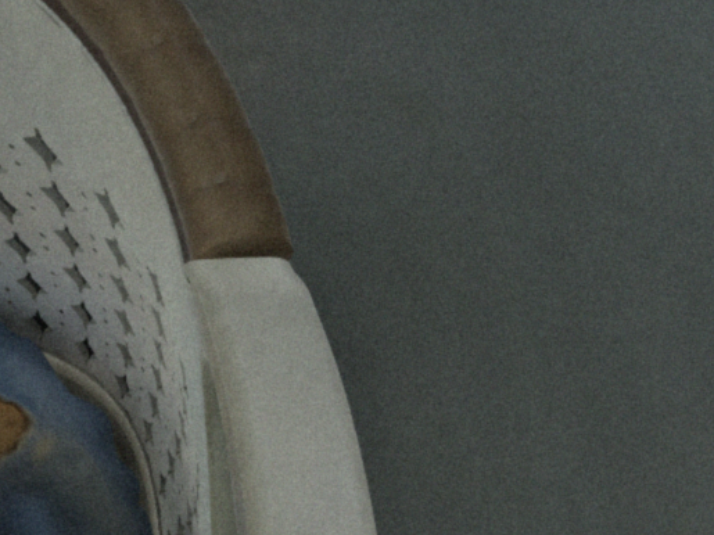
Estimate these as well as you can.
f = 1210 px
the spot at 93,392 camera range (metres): 0.25
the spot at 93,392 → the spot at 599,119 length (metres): 0.13
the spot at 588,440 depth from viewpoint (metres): 0.26
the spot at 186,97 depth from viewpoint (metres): 0.11
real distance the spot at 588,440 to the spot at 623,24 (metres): 0.10
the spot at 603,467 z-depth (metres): 0.26
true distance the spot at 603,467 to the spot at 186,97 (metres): 0.17
